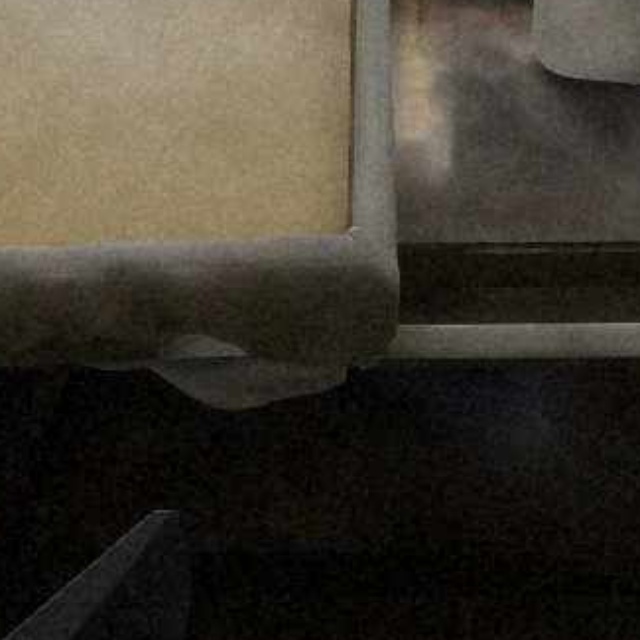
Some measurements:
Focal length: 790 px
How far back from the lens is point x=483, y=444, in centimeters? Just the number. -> 124.0
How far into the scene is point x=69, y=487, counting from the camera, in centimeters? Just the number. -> 129.7
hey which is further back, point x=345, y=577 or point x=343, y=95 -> point x=345, y=577
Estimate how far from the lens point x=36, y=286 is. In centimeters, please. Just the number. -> 31.8
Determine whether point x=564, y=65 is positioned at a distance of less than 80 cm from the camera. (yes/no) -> yes
